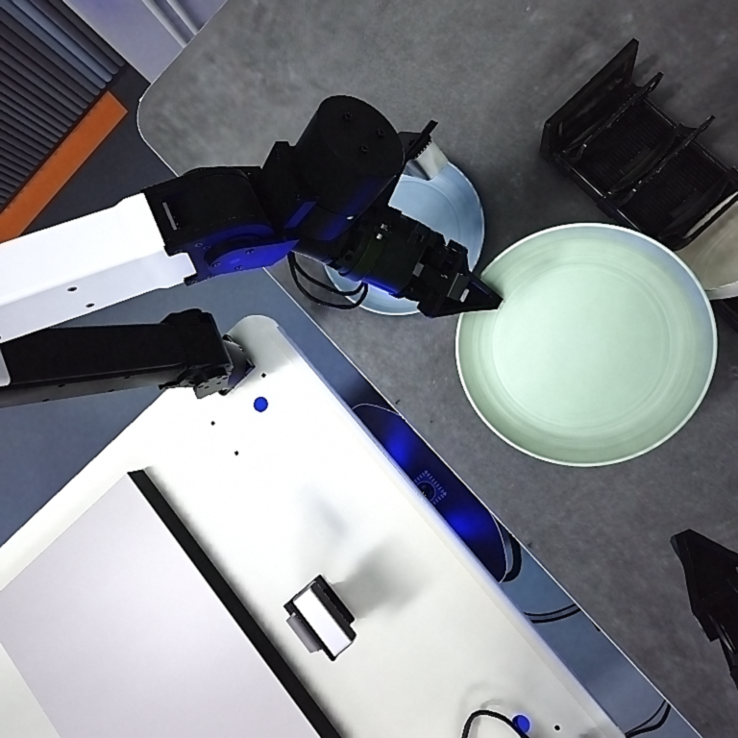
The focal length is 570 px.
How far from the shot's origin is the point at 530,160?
0.657 m

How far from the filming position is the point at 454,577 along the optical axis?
2.120 feet

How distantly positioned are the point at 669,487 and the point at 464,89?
1.681 ft

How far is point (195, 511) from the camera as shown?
0.714 metres

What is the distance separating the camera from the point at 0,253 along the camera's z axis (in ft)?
1.078

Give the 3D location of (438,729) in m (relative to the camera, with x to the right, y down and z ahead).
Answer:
(0.079, 0.407, 0.637)

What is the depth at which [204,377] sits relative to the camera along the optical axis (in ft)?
1.928

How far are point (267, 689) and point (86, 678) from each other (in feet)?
0.771

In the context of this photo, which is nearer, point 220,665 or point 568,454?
point 568,454

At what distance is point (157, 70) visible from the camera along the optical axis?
157.4 cm

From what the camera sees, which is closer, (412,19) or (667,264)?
(667,264)

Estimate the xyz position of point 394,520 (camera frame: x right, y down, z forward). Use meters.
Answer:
(0.030, 0.178, 0.664)

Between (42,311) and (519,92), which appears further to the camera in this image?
(519,92)

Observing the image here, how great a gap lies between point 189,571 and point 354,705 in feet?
0.814

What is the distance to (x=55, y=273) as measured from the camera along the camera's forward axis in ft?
1.082

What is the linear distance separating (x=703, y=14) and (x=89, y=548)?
949mm

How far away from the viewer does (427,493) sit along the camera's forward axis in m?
1.206
